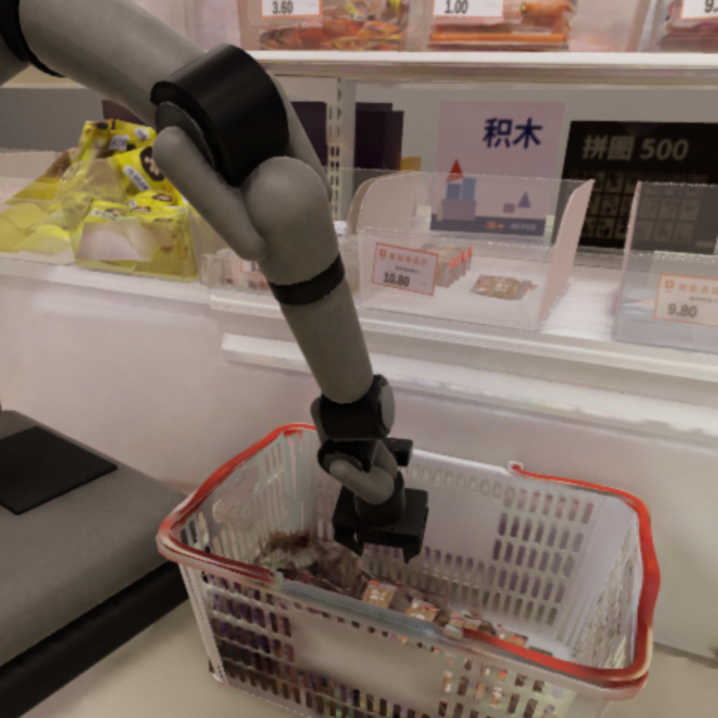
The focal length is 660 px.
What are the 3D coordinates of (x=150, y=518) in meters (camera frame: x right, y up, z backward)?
(-0.257, -0.197, -0.775)

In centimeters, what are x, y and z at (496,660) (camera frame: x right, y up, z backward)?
(11.7, -25.9, -54.4)

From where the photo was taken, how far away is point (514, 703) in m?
0.692

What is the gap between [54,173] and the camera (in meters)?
1.212

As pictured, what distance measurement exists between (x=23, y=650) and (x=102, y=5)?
605 millimetres

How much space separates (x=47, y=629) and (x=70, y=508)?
0.522 feet

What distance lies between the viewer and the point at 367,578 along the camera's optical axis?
0.896 m

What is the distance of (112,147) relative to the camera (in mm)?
1204

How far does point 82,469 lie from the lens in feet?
2.792

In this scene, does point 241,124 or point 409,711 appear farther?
point 409,711

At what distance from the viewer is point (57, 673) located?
0.670m

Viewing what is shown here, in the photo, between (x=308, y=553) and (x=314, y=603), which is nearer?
(x=314, y=603)

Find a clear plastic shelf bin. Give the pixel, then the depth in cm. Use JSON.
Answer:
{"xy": [532, 238], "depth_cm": 102.5}

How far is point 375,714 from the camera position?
2.181ft

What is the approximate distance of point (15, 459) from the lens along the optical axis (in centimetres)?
87.0

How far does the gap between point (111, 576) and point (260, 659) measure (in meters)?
0.198

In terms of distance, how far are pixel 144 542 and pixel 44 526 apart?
11.8 cm

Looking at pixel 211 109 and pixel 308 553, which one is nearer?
pixel 211 109
